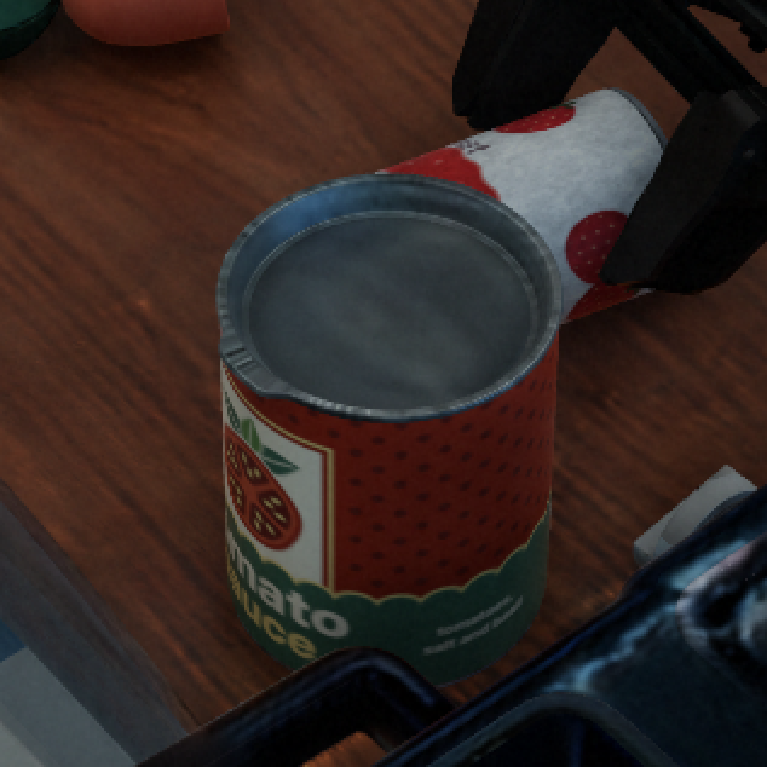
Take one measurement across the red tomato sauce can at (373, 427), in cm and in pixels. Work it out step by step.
Physical size ≈ 6.4 cm
Opposite edges: (222, 419), (553, 438)
Size in the image = √((553 - 222)² + (438 - 419)²) = 332 px
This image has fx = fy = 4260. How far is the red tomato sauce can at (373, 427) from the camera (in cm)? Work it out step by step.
Distance from the camera = focal length × physical size / size in the image = 4260 × 6.4 / 332 = 82.1 cm
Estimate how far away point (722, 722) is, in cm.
79.8
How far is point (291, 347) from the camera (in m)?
0.814
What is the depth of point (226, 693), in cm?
84.9
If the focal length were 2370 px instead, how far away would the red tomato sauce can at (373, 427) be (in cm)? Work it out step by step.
Distance from the camera = focal length × physical size / size in the image = 2370 × 6.4 / 332 = 45.7 cm
